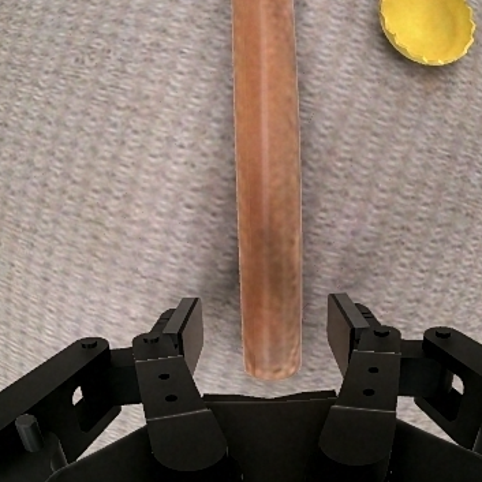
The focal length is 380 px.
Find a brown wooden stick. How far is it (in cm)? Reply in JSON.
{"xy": [257, 93], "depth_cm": 13.7}
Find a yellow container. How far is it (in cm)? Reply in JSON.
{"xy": [428, 19], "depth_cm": 15.4}
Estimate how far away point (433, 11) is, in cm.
15.3
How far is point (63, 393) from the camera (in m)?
0.076
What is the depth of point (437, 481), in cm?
4.4
